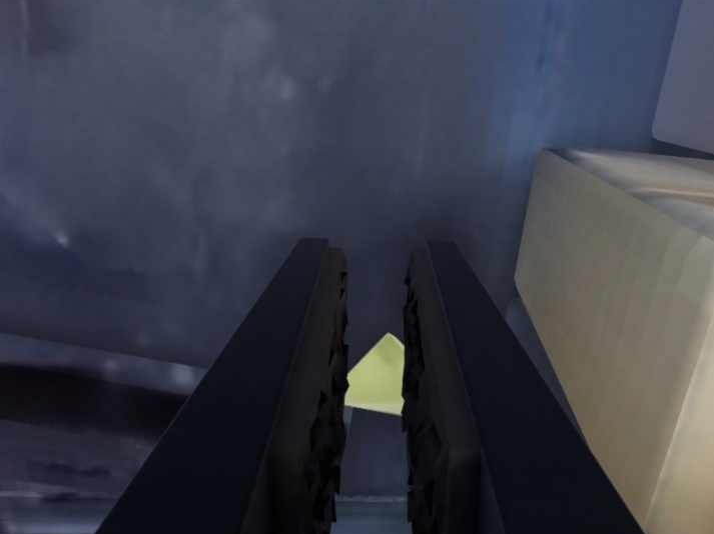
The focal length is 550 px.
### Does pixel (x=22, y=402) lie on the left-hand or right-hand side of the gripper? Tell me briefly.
Left, no doubt.

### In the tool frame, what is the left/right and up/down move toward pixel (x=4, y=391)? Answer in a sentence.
That's 6.4 cm left and 1.6 cm down.

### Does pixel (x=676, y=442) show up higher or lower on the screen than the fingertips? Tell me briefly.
Pixel (x=676, y=442) is lower in the image.

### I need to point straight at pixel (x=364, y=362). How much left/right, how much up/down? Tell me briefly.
0.2 cm left and 1.1 cm down.

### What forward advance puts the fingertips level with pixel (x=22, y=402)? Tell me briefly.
Pixel (x=22, y=402): 0.9 cm.

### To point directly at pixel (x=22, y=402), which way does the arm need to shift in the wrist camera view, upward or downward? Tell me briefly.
Needs to go down.

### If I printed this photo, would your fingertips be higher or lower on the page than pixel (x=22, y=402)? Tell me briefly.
The fingertips are higher in the photo.

